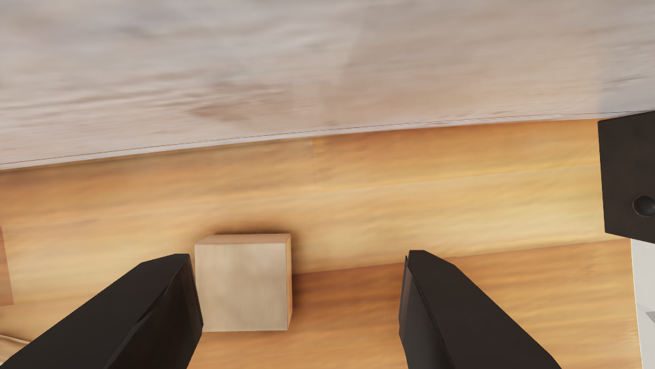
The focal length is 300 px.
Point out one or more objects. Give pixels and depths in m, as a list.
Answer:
- small light wooden block (243, 277): 0.098 m

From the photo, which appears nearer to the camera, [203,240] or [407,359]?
[407,359]

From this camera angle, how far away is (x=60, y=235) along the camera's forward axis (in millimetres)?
112

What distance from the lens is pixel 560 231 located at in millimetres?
113

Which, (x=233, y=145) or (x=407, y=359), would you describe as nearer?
(x=407, y=359)

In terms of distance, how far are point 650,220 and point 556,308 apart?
4.3 cm

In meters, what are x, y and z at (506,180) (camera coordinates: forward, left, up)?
(0.112, -0.066, 0.001)

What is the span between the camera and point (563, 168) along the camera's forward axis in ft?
0.368

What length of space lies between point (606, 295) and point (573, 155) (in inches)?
2.15

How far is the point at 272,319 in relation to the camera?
99mm

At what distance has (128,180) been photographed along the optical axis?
0.111m

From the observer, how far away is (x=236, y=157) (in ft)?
0.365

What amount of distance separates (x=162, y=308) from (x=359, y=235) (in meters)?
0.069

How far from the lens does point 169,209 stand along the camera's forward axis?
0.367 feet

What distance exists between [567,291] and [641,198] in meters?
0.041

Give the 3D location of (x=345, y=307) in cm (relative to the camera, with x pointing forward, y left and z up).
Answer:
(11.4, -0.7, -4.6)

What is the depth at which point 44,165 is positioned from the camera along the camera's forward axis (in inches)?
4.37

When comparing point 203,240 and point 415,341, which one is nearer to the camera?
point 415,341
